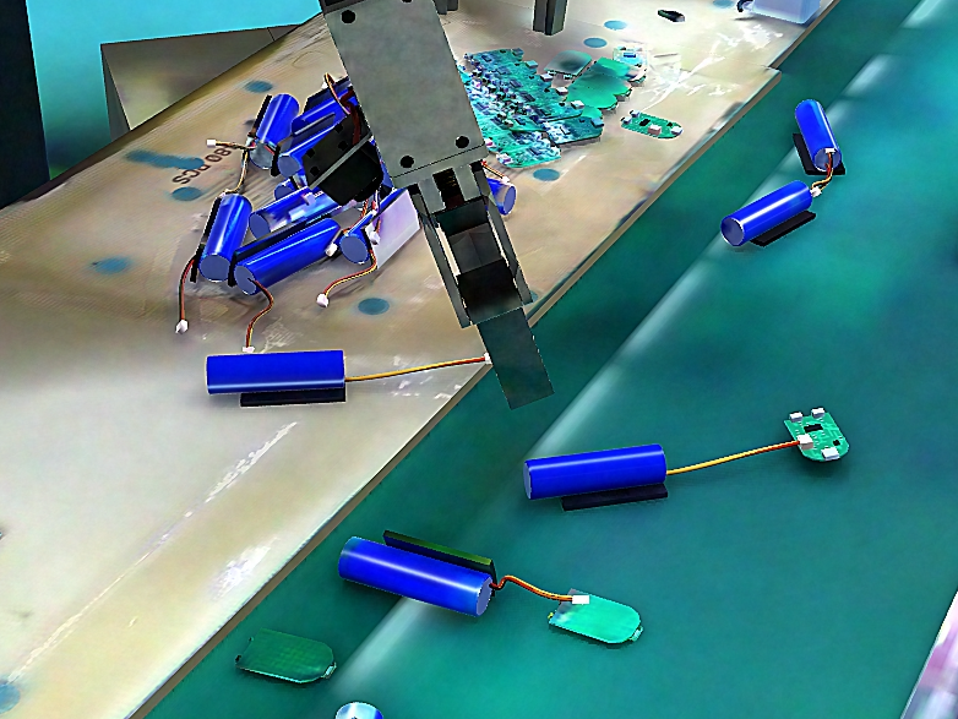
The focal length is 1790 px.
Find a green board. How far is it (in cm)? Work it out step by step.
Position in the image: (268, 653)
Edges: (247, 647), (334, 668)
Size in pixels = sqrt((334 - 247)^2 + (668 - 647)^2) = 89 px
Real size ≈ 3.8 cm
Depth = focal length * real size / size in pixels = 1790 * 3.8 / 89 = 76.4 cm
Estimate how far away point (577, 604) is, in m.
0.808
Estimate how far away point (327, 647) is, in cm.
77.3
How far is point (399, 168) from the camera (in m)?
0.706
